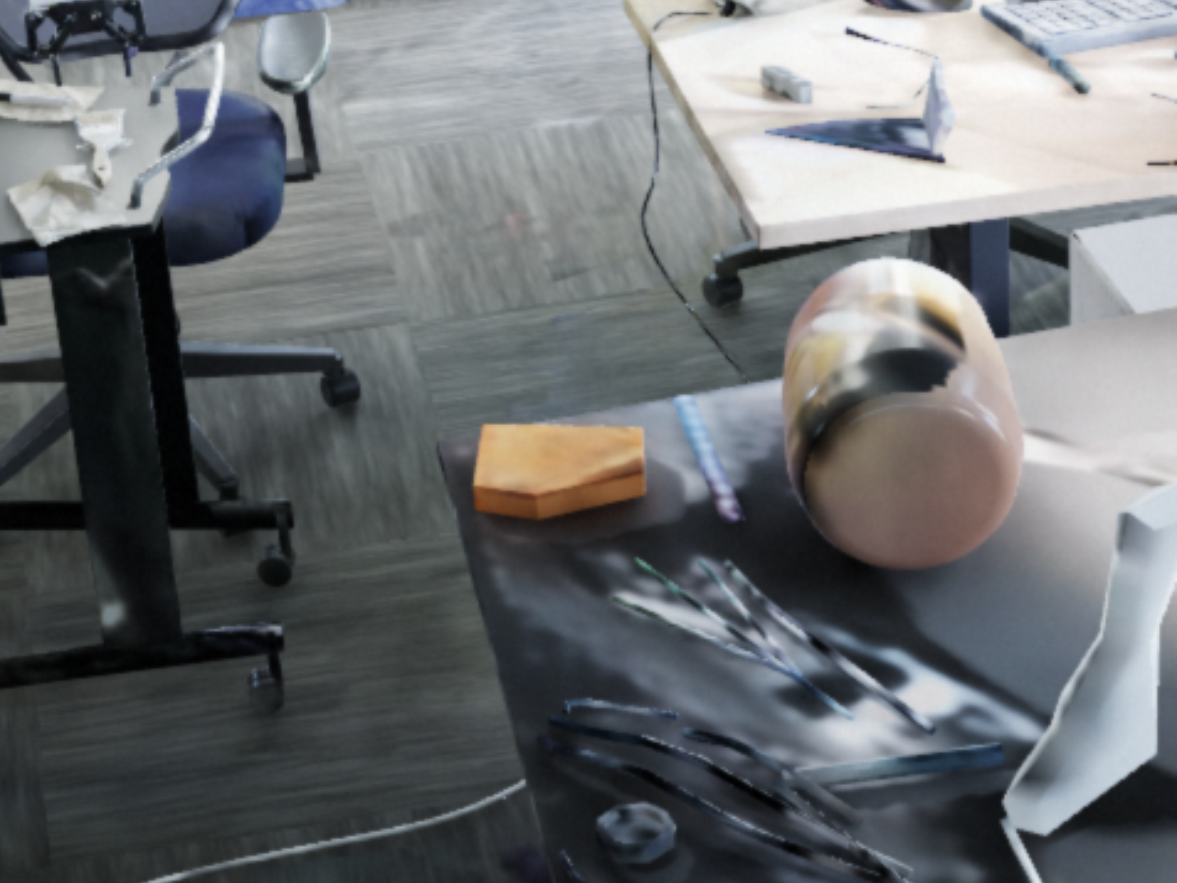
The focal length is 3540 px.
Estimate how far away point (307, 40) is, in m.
4.83
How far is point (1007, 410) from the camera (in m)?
3.53
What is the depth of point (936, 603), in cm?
354.4
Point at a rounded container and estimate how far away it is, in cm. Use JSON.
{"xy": [926, 464], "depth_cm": 350.6}
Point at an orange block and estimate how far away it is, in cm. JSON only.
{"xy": [531, 482], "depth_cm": 375.6}
